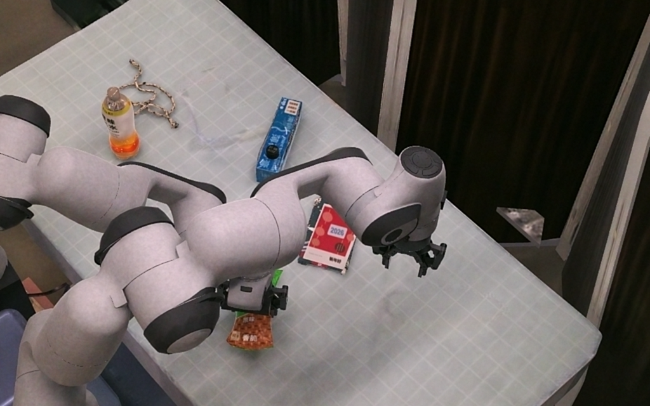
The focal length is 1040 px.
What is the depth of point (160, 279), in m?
1.419
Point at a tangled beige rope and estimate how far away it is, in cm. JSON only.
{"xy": [144, 106], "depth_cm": 237.8}
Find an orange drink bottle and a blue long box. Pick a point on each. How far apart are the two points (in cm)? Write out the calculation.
Orange drink bottle: at (119, 117), depth ≈ 220.6 cm
Blue long box: at (285, 120), depth ≈ 233.7 cm
Offset across the image ≈ 34.8 cm
Depth offset = 233.7 - 220.6 = 13.1 cm
Straight-line distance = √(offset across the image² + depth offset²) = √(34.8² + 13.1²) = 37.2 cm
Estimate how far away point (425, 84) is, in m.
2.440
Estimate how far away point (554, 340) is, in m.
2.099
